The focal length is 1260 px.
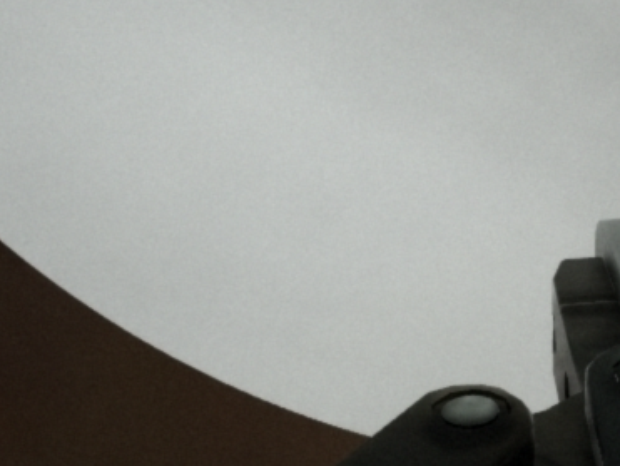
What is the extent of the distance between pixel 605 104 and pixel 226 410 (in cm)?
75.9

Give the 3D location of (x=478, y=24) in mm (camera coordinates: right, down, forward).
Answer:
(67, -83, 495)

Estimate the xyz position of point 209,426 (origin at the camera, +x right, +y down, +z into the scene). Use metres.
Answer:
(-0.093, 0.181, 1.195)

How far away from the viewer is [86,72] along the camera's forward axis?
503mm

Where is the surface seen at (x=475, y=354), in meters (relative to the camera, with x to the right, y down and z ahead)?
(0.084, 0.062, 0.635)

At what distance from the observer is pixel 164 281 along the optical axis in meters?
0.587

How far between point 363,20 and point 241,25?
47mm

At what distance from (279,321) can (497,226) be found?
116mm

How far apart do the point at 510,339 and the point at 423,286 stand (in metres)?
0.062

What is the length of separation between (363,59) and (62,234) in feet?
0.520

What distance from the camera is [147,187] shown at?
547 millimetres

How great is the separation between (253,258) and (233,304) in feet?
0.106

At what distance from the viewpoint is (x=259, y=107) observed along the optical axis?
519mm

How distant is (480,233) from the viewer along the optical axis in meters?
0.575

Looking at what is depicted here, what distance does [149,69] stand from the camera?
0.503 meters

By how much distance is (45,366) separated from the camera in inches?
44.78

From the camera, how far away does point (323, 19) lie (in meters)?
0.490

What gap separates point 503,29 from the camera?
0.497 meters
